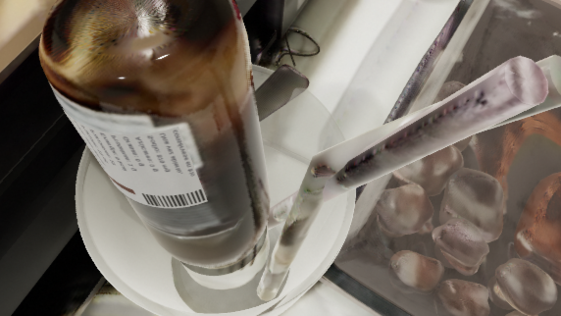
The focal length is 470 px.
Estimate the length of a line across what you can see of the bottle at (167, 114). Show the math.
Physical size ≈ 4.7 cm
Edges: (99, 162), (250, 58)
Size in the image = √((250 - 99)² + (162 - 58)²) = 183 px
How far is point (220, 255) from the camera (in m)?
0.166
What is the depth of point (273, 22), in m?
0.315
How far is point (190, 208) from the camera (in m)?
0.136
